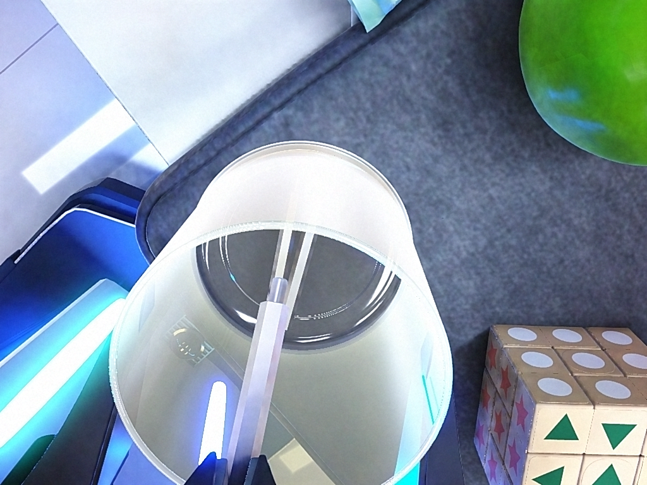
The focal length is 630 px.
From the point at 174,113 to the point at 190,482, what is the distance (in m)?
0.187

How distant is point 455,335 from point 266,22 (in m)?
0.144

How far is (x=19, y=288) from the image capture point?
95.4 centimetres

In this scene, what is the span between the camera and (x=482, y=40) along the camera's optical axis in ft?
0.710

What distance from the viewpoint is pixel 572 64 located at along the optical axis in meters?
0.165

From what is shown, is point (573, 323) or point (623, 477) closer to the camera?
point (623, 477)

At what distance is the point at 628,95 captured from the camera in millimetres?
157

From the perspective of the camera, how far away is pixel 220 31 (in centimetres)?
24.3

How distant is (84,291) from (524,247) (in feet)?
2.755

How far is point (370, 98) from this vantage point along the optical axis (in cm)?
22.1

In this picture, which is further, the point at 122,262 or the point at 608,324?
the point at 122,262

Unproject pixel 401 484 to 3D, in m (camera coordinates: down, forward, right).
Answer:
(0.075, 0.196, 0.024)

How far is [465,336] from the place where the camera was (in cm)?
25.6

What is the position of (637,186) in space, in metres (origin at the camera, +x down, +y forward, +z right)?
(-0.021, 0.238, 0.118)

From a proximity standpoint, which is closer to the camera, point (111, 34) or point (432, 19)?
point (432, 19)

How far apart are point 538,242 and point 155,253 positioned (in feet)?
0.481

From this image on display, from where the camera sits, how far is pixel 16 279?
94.8 centimetres

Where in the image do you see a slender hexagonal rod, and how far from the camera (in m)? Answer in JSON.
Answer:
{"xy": [237, 467], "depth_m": 0.104}
